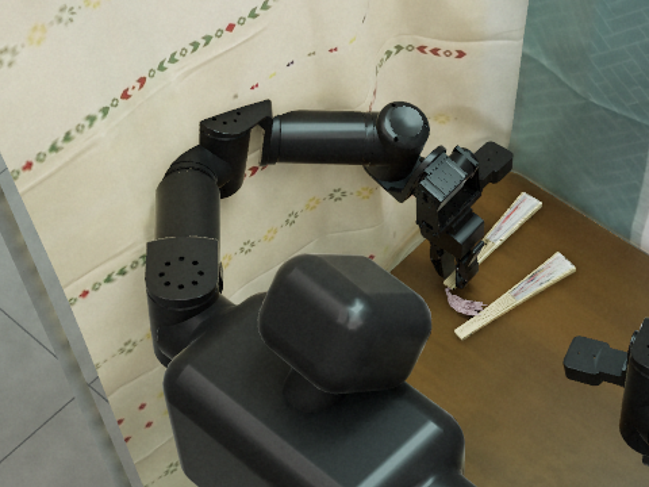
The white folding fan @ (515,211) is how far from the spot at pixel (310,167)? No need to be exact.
36 cm

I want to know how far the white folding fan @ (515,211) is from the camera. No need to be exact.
246 cm

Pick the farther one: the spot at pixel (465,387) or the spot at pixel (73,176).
The spot at pixel (465,387)

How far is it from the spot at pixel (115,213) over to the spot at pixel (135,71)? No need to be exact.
21 cm

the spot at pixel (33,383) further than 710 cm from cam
No

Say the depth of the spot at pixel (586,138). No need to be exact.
232 cm

